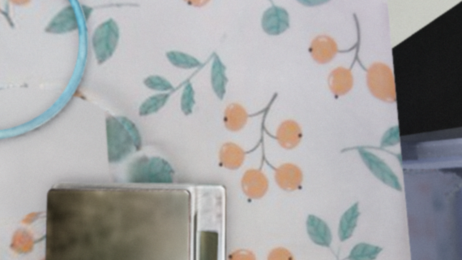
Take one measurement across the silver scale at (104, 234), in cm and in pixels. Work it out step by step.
Actual size ≈ 12.5 cm
Edge pixels: (45, 257), (226, 259)
Size in the image = √((226 - 45)² + (259 - 257)²) = 181 px
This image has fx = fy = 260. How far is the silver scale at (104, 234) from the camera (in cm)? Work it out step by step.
Depth = focal length · actual size / size in the image = 260 · 12.5 / 181 = 18.0 cm
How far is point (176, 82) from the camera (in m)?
0.20
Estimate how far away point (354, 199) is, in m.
0.19
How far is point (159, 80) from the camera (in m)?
0.20
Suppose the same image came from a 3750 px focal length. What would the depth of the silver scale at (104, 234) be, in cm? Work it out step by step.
Depth = focal length · actual size / size in the image = 3750 · 12.5 / 181 = 259.0 cm
